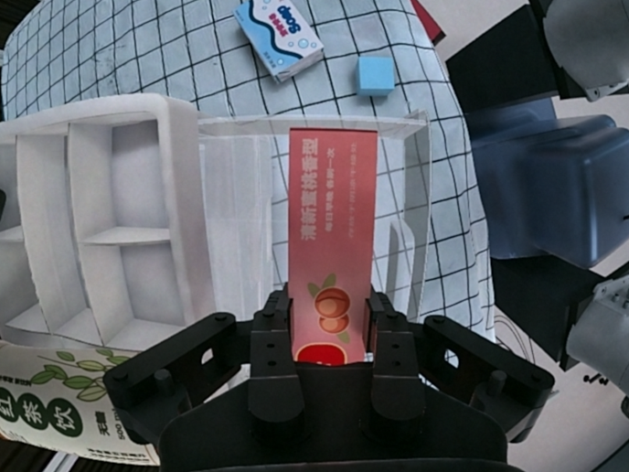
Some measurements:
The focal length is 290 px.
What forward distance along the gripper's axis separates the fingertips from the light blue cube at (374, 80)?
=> 14.4 cm.
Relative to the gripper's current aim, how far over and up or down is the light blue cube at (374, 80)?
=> 4.9 cm right, 16.3 cm up.
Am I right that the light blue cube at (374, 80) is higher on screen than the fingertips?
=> Yes.
